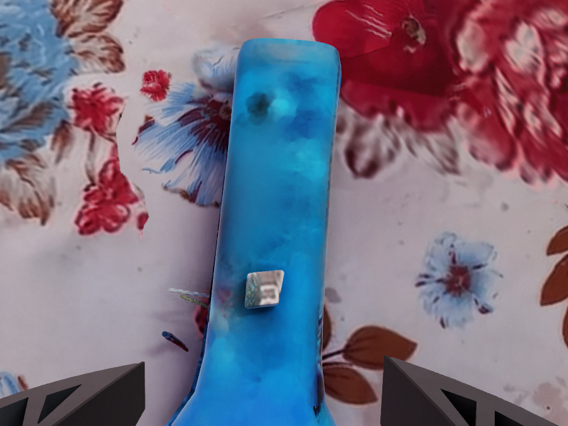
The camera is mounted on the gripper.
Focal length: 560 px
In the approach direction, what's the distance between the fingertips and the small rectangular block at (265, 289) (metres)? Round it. About 0.05 m.
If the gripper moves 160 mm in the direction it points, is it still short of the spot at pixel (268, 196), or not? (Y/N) N
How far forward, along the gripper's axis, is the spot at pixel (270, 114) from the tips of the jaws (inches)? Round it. I'd say 3 in.
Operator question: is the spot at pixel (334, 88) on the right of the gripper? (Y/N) Y
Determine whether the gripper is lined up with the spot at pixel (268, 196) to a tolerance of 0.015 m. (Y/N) N
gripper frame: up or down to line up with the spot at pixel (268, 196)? The gripper should go up.
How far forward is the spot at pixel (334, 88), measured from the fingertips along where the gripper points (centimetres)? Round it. Looks like 9 cm.
